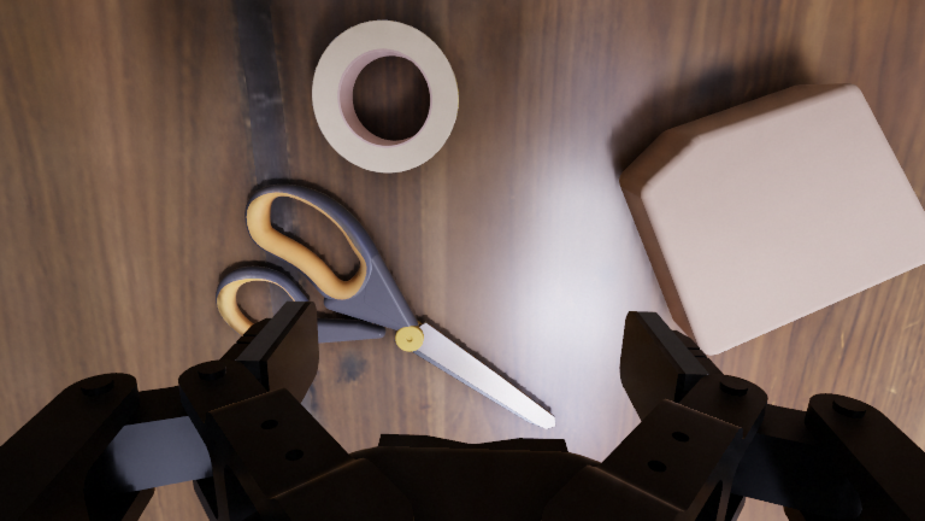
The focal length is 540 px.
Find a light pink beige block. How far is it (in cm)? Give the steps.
Pixel: (791, 181)
Opposite edges: (729, 107), (817, 309)
Apparent size = √((817 − 729)² + (309 − 107)²) = 220 px
Real size ≈ 10.0 cm
Distance = focal length × real size ÷ apparent size = 540 × 10.0 ÷ 220 = 24.5 cm
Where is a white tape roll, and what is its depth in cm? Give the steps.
Pixel: (330, 93)
Opposite edges: (385, 20), (385, 172)
Apparent size = 172 − 20 = 152 px
Real size ≈ 6.3 cm
Distance = focal length × real size ÷ apparent size = 540 × 6.3 ÷ 152 = 22.4 cm
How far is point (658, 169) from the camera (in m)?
0.231
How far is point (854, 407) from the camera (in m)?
0.096
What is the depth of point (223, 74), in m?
0.255
